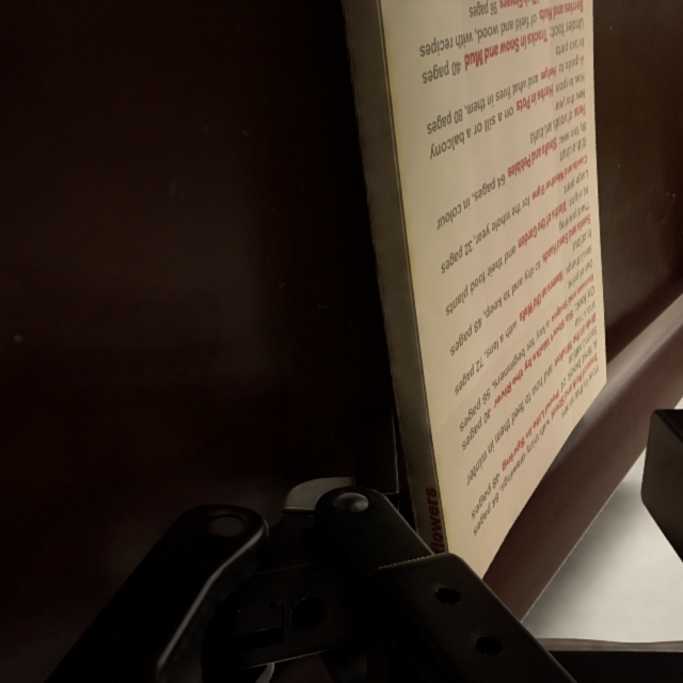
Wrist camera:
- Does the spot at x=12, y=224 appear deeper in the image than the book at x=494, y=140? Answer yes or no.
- No
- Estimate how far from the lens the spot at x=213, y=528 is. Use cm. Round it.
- About 11 cm
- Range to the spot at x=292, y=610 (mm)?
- About 116 mm
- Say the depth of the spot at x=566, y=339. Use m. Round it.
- About 0.23 m
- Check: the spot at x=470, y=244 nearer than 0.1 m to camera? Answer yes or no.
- No
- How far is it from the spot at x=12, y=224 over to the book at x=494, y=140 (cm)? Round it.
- About 11 cm
